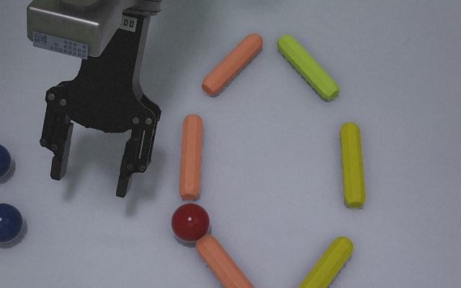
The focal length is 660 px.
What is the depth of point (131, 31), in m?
0.506
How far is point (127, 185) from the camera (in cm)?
54.4
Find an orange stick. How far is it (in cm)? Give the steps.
Location: (219, 268)
Edge pixels: (214, 273), (232, 259)
Size in pixels = sqrt((232 - 214)^2 + (273 - 259)^2) = 23 px
Physical size ≈ 2.0 cm
Depth = focal length * physical size / size in pixels = 660 * 2.0 / 23 = 57.4 cm
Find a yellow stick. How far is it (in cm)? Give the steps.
Location: (323, 266)
Edge pixels: (318, 260), (336, 273)
Size in pixels = sqrt((336 - 318)^2 + (273 - 260)^2) = 22 px
Physical size ≈ 1.9 cm
Depth = focal length * physical size / size in pixels = 660 * 1.9 / 22 = 57.0 cm
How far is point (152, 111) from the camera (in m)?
0.525
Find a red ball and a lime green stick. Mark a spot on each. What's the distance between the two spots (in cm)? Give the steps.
Red ball: at (182, 222), depth ≈ 55.9 cm
Lime green stick: at (307, 63), depth ≈ 66.3 cm
Gap across the image ≈ 18.9 cm
Depth gap = 66.3 - 55.9 = 10.4 cm
Straight-line distance = sqrt(gap across the image^2 + depth gap^2) = sqrt(18.9^2 + 10.4^2) = 21.6 cm
